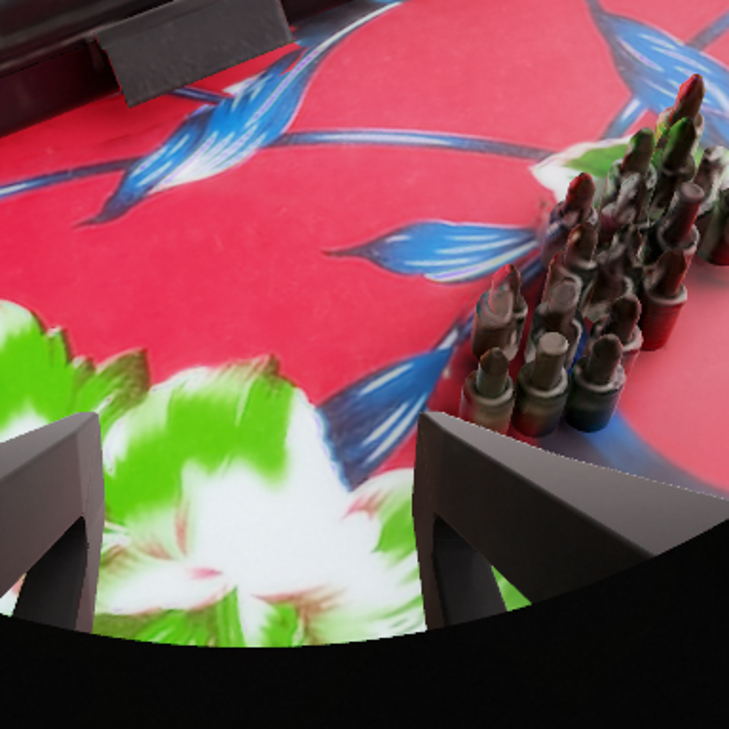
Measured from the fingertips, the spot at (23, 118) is 19.3 centimeters away.
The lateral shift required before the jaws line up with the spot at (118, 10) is 3.6 centimeters to the left.
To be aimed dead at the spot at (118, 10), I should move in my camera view up.
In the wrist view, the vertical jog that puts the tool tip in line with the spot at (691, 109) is 1.1 centimeters up.
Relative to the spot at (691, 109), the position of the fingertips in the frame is lower.
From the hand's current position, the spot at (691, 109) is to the right.
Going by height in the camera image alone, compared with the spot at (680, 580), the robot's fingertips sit higher.
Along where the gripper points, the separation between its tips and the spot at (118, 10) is 18.1 centimeters.
